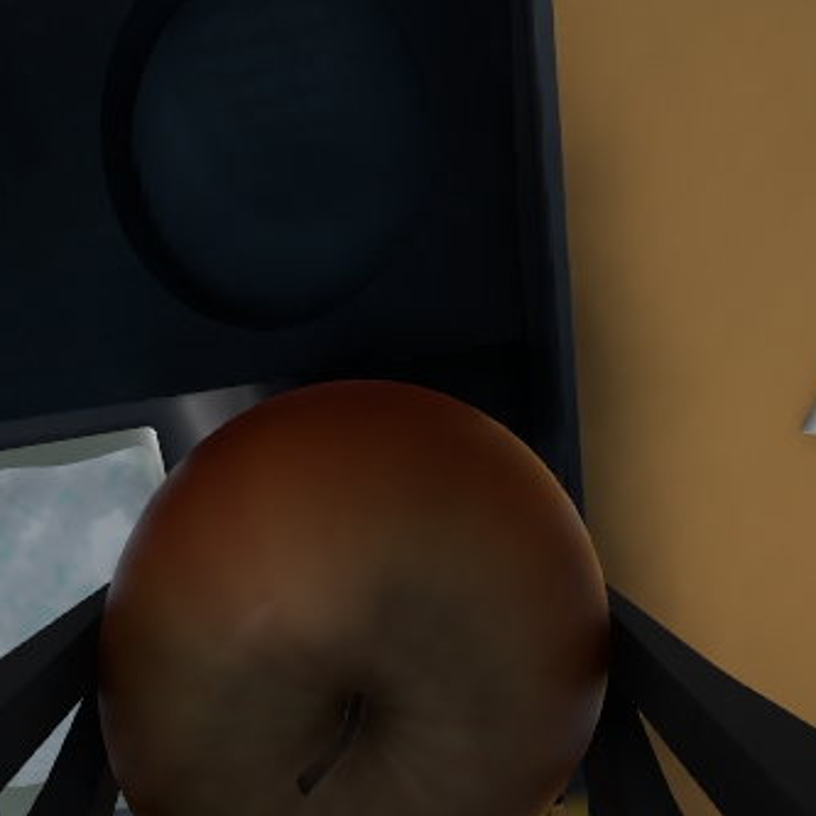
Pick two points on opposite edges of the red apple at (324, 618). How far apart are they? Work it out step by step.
Physical size ≈ 6.8 cm
Edge pixels: (102, 618), (610, 618)
Size in pixels = 610 − 102 = 508 px
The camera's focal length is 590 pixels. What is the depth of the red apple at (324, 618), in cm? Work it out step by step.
Depth = focal length × physical size ÷ size in pixels = 590 × 6.8 ÷ 508 = 7.9 cm
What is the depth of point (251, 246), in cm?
14.0
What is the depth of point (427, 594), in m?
0.070
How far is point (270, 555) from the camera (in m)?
0.069
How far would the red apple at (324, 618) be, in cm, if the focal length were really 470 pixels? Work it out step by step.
Depth = focal length × physical size ÷ size in pixels = 470 × 6.8 ÷ 508 = 6.3 cm
